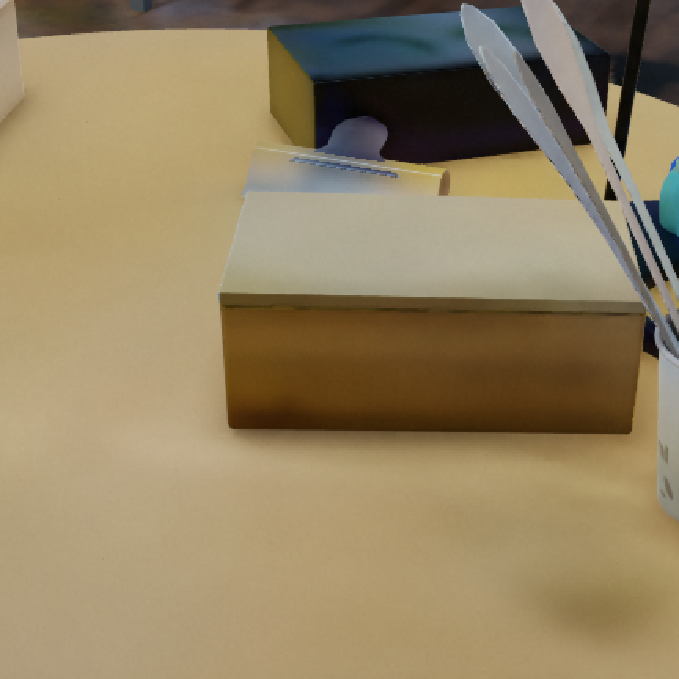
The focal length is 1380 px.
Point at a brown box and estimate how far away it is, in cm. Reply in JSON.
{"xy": [362, 378], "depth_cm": 75.2}
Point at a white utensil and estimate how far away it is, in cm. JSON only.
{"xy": [539, 13], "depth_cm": 67.6}
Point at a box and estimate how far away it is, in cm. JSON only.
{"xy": [445, 242], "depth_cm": 78.4}
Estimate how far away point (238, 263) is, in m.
0.749
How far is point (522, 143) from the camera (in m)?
1.118
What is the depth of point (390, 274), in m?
0.748
